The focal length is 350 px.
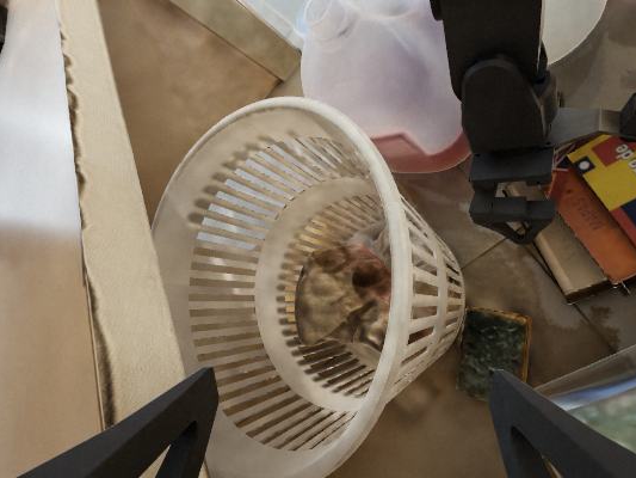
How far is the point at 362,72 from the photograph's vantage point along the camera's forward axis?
12.82 inches

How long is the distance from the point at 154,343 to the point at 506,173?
11.26 inches

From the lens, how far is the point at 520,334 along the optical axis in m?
0.364

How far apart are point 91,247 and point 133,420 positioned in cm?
14.1

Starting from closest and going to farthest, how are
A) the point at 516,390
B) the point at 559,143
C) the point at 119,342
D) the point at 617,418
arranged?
the point at 516,390, the point at 119,342, the point at 559,143, the point at 617,418

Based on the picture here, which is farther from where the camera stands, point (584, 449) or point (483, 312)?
point (483, 312)

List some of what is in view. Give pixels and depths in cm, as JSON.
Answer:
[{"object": "white plastic wastebasket", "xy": [239, 459], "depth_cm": 26.8}]

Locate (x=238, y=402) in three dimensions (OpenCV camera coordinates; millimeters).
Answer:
(-75, 154, 341)

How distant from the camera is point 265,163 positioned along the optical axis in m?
0.364

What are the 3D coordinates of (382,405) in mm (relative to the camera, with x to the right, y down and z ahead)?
(34, 87, 184)

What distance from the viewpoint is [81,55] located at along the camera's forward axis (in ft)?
0.967

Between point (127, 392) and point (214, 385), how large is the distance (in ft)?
0.241

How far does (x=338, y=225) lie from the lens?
486 mm

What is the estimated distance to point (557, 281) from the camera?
1.142ft

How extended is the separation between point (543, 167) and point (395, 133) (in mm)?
154

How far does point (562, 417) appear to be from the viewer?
73 millimetres

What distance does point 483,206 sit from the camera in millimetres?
306

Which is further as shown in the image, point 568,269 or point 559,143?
point 568,269
